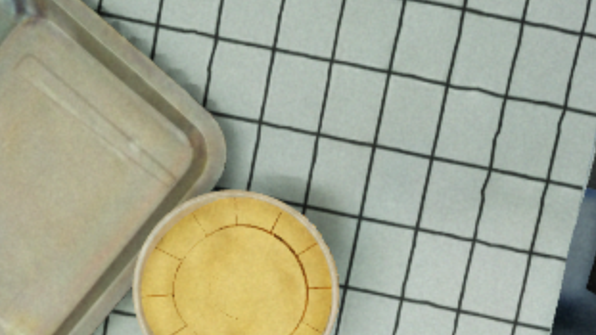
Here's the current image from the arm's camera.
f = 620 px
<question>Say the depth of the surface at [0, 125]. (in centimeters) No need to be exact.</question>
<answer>43 centimeters.</answer>
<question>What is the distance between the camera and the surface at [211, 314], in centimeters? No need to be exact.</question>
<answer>37 centimeters.</answer>
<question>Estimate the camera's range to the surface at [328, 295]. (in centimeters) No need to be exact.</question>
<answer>35 centimeters.</answer>
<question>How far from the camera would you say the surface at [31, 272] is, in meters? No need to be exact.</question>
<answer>0.42 meters.</answer>
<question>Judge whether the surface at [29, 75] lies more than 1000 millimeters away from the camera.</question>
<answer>No.</answer>
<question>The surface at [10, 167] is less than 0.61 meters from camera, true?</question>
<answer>Yes.</answer>
